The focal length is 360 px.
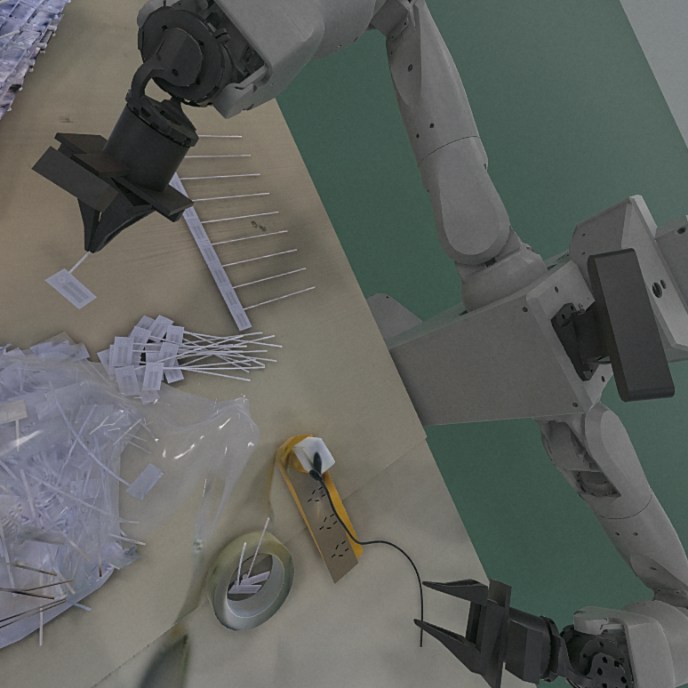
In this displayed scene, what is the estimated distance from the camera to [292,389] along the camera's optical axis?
0.623 meters

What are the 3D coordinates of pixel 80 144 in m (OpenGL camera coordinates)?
(-0.235, 0.183, -0.356)

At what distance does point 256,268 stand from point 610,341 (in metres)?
0.540

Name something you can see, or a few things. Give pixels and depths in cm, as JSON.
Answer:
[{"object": "loose white tag", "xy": [80, 299], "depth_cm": 41.9}, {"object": "tape roll", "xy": [279, 592], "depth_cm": 51.2}]

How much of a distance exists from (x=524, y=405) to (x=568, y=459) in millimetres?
177

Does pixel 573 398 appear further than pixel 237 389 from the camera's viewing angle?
No

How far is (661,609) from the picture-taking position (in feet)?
1.740

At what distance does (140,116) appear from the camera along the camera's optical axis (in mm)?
347

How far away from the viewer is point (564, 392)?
0.469 m

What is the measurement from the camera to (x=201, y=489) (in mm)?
534

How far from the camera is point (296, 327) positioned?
653mm

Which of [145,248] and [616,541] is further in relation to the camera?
[616,541]

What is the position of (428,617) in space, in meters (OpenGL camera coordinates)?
(0.155, -0.486, -0.645)

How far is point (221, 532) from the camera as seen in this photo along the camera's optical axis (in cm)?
53.3

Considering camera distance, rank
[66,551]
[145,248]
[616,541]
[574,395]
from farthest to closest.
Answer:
[616,541] → [145,248] → [574,395] → [66,551]

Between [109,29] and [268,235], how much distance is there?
404 millimetres

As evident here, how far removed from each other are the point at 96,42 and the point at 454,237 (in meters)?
0.652

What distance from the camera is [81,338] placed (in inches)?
20.33
